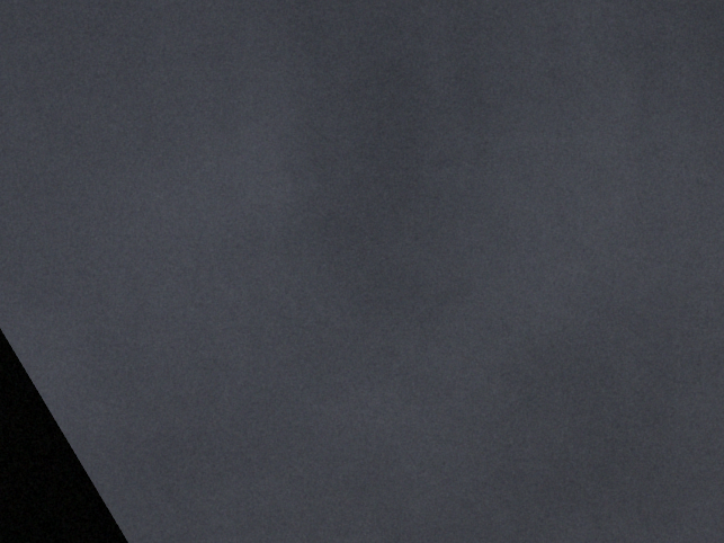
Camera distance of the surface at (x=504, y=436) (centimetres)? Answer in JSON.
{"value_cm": 13.2}
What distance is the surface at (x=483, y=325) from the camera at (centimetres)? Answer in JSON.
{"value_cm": 13.1}
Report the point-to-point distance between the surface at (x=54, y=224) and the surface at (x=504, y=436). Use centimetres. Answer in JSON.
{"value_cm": 7.2}
